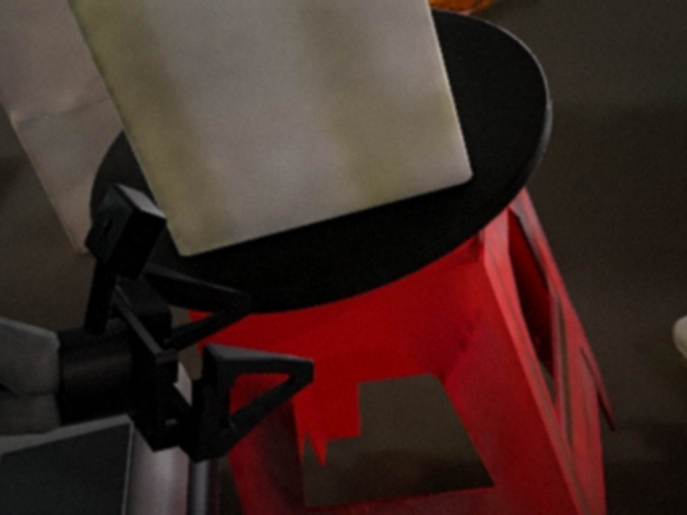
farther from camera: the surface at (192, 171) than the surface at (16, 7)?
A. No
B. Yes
A. No

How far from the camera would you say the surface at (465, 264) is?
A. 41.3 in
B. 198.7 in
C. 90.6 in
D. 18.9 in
A. 41.3 in

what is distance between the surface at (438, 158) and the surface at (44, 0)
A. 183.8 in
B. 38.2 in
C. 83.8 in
B. 38.2 in

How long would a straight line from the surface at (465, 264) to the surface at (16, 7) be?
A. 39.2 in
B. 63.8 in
A. 39.2 in

